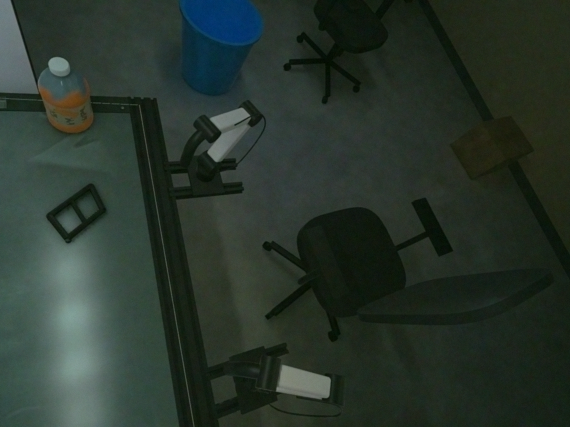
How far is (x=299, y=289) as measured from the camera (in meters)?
1.785

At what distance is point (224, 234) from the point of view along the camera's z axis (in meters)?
1.871

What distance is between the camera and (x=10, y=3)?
2.541 feet

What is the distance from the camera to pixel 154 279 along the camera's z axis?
3.046 feet

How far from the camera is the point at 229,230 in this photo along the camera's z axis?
1892mm

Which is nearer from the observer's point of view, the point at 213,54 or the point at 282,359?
the point at 282,359

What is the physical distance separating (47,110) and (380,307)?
1194 mm

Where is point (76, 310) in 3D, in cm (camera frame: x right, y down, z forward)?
(-50.0, 23.4, 83.4)

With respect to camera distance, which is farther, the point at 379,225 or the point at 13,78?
the point at 379,225

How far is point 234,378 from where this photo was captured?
0.891 m

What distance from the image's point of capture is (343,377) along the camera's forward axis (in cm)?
73.8

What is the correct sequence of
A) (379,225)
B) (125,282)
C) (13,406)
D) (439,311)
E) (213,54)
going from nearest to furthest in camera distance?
1. (13,406)
2. (125,282)
3. (439,311)
4. (379,225)
5. (213,54)

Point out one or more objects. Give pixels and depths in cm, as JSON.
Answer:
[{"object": "blue bin", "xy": [209, 69], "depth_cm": 199.1}, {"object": "orange bottle", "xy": [64, 92], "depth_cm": 86.0}]

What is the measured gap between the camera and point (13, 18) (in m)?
0.805

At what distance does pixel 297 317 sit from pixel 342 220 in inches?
23.78

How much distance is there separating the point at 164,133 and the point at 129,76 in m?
0.420

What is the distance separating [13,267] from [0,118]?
0.426 meters

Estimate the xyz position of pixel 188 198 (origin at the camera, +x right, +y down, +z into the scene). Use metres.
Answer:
(-0.301, -0.048, 1.079)
